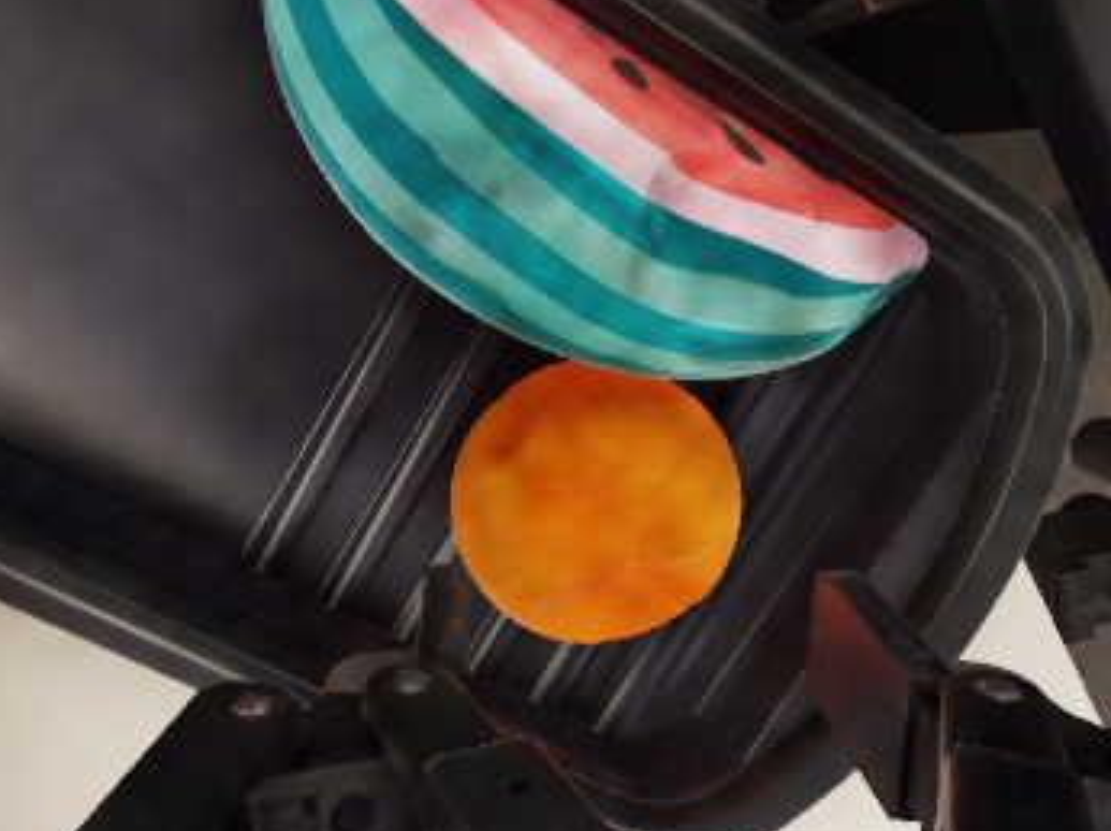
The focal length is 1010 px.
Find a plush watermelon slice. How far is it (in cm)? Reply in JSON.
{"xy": [484, 127], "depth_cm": 14.9}
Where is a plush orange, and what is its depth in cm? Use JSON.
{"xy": [616, 533], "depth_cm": 17.4}
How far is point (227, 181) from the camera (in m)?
0.19
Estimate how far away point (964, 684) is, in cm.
12.3
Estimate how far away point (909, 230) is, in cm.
18.5
